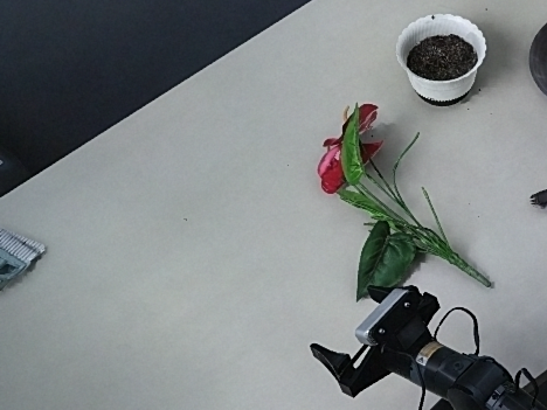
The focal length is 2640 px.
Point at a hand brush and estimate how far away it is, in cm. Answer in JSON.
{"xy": [19, 258], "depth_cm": 349.9}
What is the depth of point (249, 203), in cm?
357.4
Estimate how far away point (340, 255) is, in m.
3.52
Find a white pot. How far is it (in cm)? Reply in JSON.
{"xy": [428, 89], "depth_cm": 362.2}
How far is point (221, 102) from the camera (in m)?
3.69
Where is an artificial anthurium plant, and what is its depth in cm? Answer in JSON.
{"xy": [393, 255], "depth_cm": 347.5}
